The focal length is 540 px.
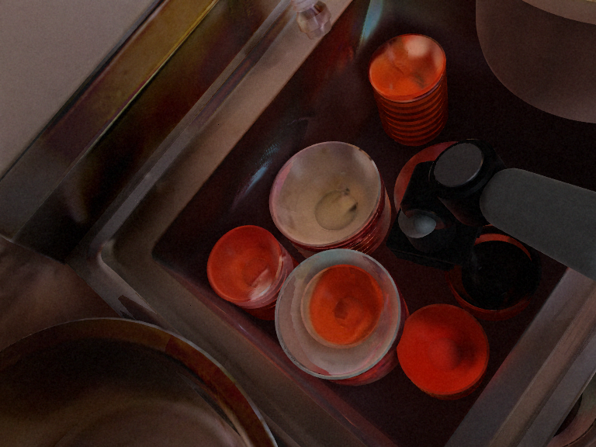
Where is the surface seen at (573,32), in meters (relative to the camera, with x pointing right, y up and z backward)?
(0.232, 0.160, -0.451)

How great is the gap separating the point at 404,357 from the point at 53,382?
436 mm

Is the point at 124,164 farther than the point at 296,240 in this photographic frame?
No

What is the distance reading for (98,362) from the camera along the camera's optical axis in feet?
2.106

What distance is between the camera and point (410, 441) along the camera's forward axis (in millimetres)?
756

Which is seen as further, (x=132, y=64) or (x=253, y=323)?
(x=253, y=323)

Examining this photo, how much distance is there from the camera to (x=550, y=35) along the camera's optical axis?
470mm

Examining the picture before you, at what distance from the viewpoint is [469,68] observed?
80.7 cm

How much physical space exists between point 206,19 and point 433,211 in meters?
0.375

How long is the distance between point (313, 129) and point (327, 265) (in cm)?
22.5

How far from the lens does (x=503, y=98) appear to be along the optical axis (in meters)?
0.815

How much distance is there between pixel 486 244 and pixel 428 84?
0.251 m

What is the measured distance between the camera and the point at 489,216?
45.2cm

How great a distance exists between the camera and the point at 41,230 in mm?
645

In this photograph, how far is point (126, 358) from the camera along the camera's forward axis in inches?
24.62

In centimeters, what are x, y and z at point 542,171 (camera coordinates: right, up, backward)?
(38.2, 8.1, -83.9)

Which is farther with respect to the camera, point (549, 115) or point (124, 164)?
point (549, 115)
